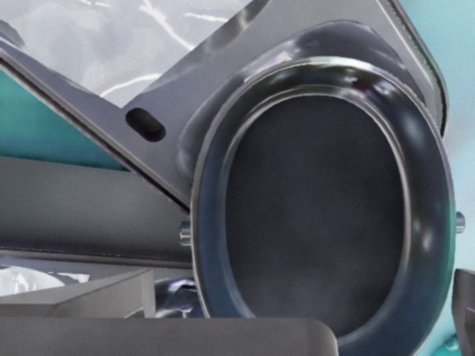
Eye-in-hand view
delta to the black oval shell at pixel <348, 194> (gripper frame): right 14 millimeters; up 24 millimeters; forward 18 millimeters
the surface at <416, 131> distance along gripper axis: 14 millimeters
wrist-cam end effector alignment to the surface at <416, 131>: right 34 millimeters; up 45 millimeters
